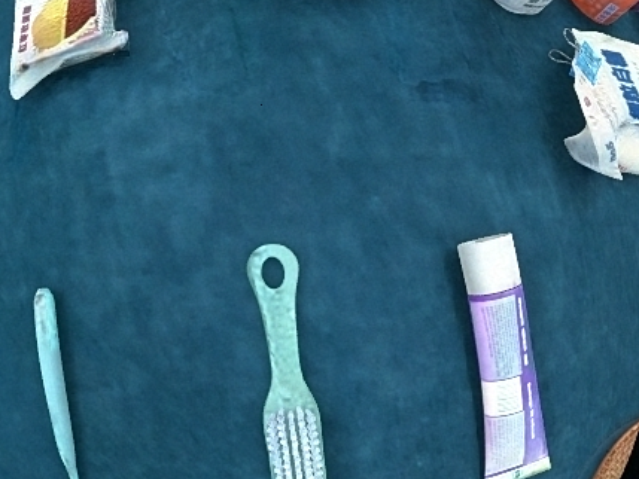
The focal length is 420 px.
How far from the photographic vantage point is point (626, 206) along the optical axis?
10.63 inches

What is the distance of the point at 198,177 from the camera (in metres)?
0.247

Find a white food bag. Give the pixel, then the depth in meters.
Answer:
(626, 127), 0.240 meters

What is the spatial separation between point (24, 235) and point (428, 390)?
0.936ft

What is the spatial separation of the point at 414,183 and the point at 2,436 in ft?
1.107

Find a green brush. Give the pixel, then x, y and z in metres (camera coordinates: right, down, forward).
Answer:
(297, 424), at (-0.012, 0.108, 0.227)

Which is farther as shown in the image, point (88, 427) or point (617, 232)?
point (617, 232)

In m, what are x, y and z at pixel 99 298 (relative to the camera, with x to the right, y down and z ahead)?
(-0.137, 0.034, 0.233)

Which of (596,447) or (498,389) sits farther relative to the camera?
(596,447)

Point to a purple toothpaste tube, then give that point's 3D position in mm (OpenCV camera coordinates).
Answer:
(517, 374), at (118, 76, 218)

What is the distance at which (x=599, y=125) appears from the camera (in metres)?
0.229

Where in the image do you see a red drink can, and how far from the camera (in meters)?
[601, 0], 0.262 meters

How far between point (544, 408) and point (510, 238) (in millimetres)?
127

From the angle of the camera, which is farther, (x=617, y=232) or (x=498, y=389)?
(x=617, y=232)

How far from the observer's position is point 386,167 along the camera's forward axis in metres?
0.257

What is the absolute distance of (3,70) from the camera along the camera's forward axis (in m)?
0.249

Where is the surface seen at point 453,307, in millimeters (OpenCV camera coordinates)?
(84, 41, 248)

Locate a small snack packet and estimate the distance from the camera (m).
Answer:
(82, 9), 0.227 m

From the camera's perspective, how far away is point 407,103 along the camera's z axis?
0.264 m

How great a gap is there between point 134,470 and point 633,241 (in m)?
0.400

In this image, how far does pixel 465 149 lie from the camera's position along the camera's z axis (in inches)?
10.35

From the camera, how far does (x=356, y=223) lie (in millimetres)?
250
